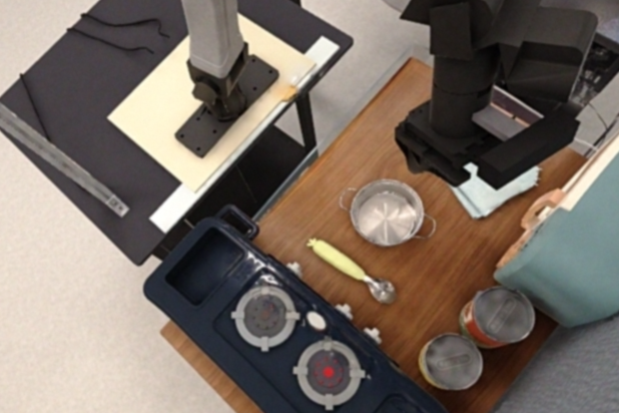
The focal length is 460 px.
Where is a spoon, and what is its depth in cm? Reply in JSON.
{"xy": [380, 289], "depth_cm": 63.9}
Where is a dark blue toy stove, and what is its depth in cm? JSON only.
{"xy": [348, 392], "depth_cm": 57.7}
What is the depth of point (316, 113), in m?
1.528
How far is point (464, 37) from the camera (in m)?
0.362
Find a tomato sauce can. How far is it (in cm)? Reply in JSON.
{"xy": [508, 307], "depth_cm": 54.5}
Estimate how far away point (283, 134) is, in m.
1.339
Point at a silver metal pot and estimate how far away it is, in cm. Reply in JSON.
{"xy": [383, 215], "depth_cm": 68.2}
